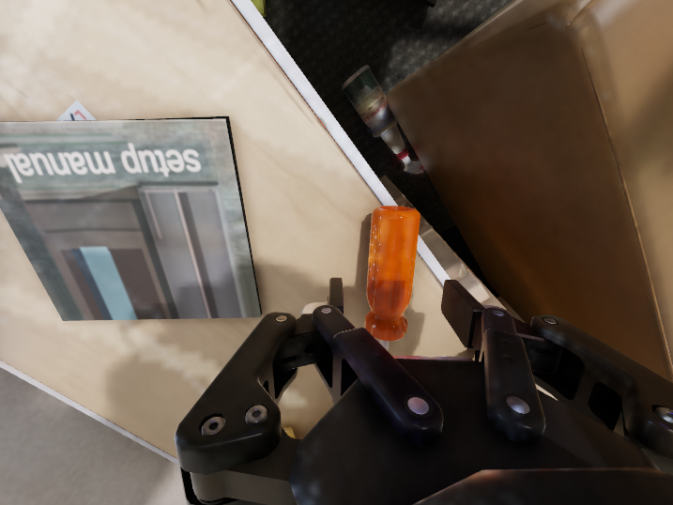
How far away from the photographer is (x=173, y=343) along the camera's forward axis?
23.4cm

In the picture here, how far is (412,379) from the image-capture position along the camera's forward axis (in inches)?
2.92

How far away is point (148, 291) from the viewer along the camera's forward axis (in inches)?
8.14

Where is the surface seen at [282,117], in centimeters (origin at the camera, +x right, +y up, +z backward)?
(-3.1, 7.8, -15.8)

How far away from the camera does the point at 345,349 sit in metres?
0.088

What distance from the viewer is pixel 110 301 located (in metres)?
0.211

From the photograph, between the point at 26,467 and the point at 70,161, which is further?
the point at 26,467

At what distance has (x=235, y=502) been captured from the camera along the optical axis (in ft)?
0.225

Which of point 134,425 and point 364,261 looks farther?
point 134,425

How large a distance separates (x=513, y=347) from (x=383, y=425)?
51mm

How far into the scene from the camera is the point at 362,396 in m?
0.077

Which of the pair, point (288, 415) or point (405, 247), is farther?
point (288, 415)

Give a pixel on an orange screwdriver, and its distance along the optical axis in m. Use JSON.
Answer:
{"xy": [381, 283], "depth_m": 0.167}

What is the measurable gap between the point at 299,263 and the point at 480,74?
0.781 feet

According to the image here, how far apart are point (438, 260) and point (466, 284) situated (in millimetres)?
59

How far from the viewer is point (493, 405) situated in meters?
0.067

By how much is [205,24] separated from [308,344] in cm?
16.6

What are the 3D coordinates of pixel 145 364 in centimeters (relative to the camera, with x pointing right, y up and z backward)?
(-16.5, -9.7, -24.5)

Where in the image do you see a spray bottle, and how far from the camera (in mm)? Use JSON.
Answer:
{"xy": [373, 101], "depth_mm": 692}
